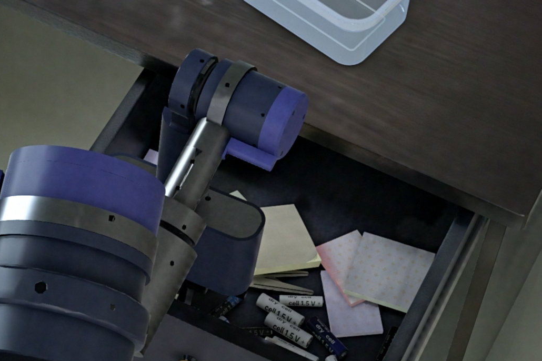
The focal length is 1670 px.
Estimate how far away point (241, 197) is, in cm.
173.7
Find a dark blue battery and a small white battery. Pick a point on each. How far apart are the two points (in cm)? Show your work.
Dark blue battery: pixel (327, 338), depth: about 164.5 cm
Small white battery: pixel (315, 300), depth: about 167.2 cm
Gap in the image plane: about 3.8 cm
Depth gap = 167.2 - 164.5 = 2.7 cm
Distance = sqrt(gap in the image plane^2 + depth gap^2) = sqrt(3.8^2 + 2.7^2) = 4.7 cm
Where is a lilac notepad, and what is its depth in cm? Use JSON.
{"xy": [363, 312], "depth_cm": 167.1}
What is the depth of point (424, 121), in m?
1.605
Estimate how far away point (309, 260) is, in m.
1.688
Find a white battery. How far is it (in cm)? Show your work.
Position in the image: (293, 316)
Edge pixels: (258, 298), (302, 323)
Apparent size = sqrt((302 - 258)^2 + (323 - 298)^2) = 51 px
Actual size: about 5.1 cm
Distance = focal length * actual size / apparent size = 1670 * 5.1 / 51 = 167.0 cm
